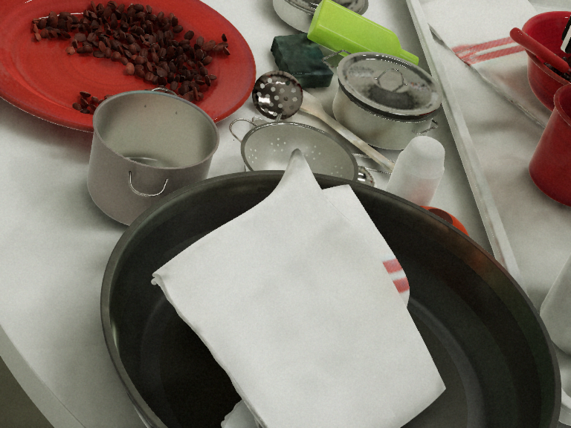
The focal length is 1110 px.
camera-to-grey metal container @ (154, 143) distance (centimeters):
89.3
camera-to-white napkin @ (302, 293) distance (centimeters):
70.2
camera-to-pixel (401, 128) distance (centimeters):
98.1
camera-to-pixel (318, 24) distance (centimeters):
105.9
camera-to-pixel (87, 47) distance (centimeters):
98.7
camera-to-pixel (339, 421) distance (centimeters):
68.7
